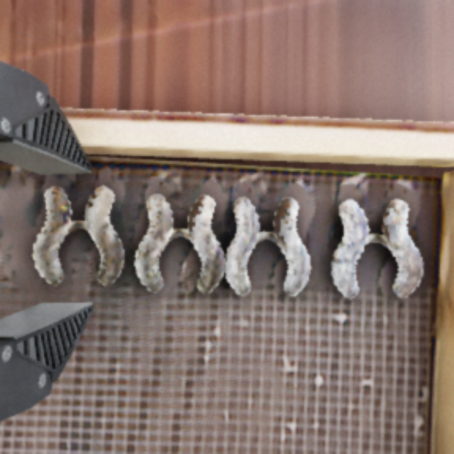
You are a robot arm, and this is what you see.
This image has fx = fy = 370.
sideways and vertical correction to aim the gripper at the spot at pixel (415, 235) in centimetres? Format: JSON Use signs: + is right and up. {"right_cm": 19.2, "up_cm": 0.1}
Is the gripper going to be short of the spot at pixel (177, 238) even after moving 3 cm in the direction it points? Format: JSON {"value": false}
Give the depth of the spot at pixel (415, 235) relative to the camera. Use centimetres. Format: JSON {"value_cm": 21.5}
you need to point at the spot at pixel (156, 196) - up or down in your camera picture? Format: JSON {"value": "up"}
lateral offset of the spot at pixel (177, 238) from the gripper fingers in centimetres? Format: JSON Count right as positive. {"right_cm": 5.4}
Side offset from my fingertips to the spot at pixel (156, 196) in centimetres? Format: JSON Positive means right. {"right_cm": 4.4}
